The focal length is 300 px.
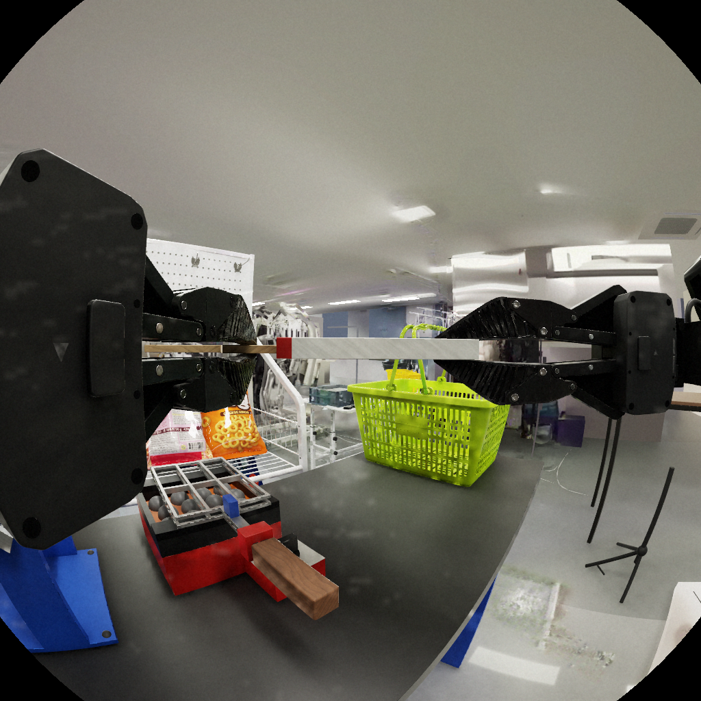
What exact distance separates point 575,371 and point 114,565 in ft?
1.64

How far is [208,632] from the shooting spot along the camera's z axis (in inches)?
6.83

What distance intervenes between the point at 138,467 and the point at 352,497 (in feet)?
1.66

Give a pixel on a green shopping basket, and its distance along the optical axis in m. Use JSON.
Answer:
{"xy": [399, 391], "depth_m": 0.597}

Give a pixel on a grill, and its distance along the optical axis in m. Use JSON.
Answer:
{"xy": [319, 596], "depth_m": 0.150}

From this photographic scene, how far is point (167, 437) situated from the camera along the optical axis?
55.7 cm

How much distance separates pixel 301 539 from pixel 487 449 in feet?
1.34

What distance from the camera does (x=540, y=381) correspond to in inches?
6.36

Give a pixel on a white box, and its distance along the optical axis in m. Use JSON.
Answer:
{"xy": [310, 349], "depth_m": 0.168}

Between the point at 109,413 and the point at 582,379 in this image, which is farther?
the point at 582,379

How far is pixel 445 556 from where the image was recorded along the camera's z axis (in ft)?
1.05

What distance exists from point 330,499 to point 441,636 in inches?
13.07

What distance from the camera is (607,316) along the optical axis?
15.3 cm

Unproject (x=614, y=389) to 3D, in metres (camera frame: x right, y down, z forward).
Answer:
(0.174, 0.026, 0.146)

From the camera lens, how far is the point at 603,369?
0.484 feet

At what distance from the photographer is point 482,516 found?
0.41m

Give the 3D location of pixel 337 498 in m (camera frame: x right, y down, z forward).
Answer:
(-0.023, 0.265, 0.499)

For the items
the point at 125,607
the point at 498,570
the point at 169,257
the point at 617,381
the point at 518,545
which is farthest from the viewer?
the point at 518,545

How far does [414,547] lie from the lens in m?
0.35

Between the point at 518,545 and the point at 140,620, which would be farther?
the point at 518,545
